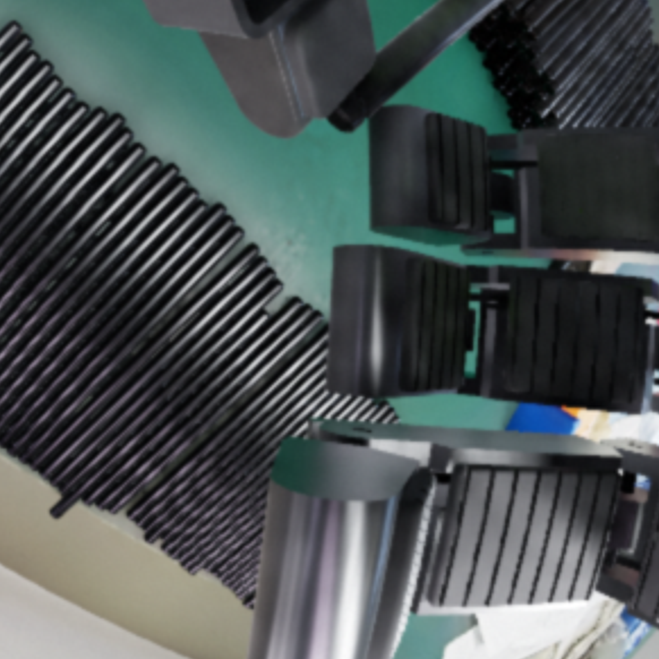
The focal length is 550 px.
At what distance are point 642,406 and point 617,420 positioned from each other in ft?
1.96

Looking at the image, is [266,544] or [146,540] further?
[146,540]

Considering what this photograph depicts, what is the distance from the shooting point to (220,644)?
145.9 cm

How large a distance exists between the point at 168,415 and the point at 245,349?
5.7 cm

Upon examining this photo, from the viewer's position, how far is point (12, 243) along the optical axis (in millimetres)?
219

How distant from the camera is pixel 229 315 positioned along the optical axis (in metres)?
0.29

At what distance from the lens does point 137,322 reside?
0.868ft

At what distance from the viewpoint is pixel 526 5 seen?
0.29m

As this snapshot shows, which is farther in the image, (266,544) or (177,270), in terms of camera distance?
(177,270)

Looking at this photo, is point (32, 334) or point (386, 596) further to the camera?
point (32, 334)

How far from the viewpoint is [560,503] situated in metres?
0.07

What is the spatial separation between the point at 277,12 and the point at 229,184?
0.708 feet

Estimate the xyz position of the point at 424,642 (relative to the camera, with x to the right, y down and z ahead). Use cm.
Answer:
(13.2, 36.6, 58.3)

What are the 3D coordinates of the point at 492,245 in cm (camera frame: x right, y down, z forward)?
(3.5, -1.8, 11.2)

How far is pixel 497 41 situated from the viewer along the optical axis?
320 millimetres

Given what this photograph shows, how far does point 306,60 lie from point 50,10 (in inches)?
8.05

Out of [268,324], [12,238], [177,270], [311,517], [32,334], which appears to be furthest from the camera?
[268,324]

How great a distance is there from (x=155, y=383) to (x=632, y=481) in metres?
0.24

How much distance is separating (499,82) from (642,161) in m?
0.28

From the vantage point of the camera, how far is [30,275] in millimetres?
228

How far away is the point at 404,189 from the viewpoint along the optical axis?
0.314 ft

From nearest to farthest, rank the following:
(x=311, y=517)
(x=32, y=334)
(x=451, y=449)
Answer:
(x=311, y=517) → (x=451, y=449) → (x=32, y=334)

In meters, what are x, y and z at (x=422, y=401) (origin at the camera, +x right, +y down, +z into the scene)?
(0.070, 0.053, 0.407)
